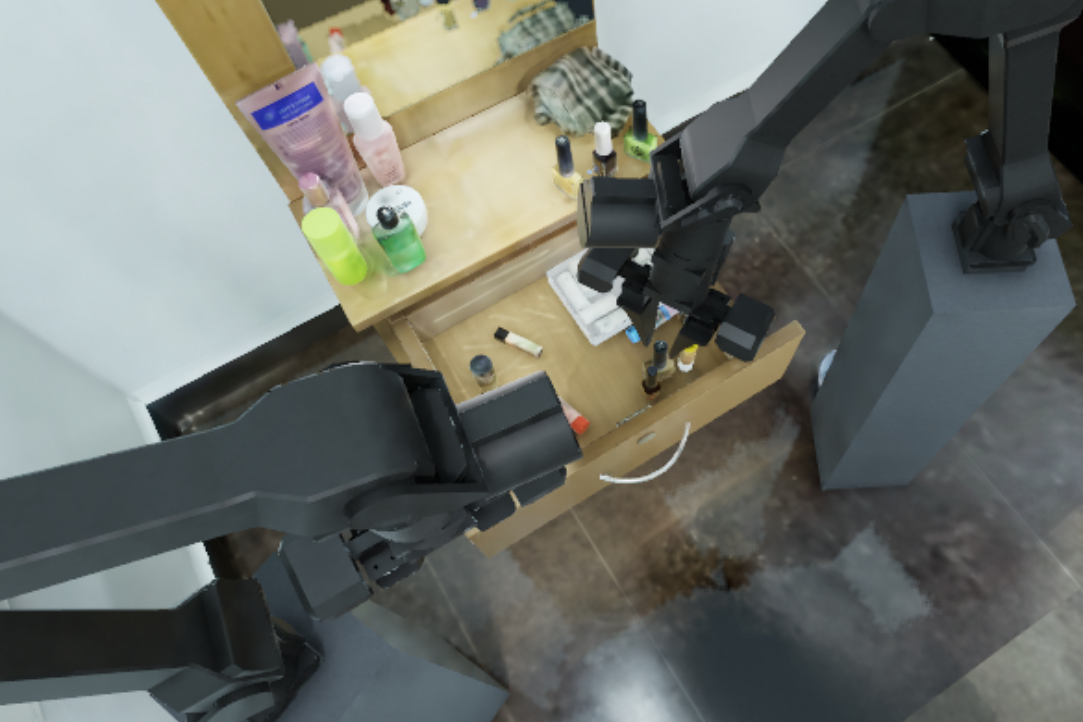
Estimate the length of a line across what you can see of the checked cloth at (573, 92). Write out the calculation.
Physical size ≈ 11.9 cm
Opposite edges: (525, 92), (634, 92)
Size in pixels = 634 - 525 = 109 px
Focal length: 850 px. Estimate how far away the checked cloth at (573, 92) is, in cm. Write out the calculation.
Depth = focal length × physical size / size in pixels = 850 × 11.9 / 109 = 92.8 cm
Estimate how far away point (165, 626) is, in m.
0.525
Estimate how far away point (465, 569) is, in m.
1.339
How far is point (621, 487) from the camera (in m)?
1.396
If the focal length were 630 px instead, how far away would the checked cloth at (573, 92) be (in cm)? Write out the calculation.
Depth = focal length × physical size / size in pixels = 630 × 11.9 / 109 = 68.8 cm
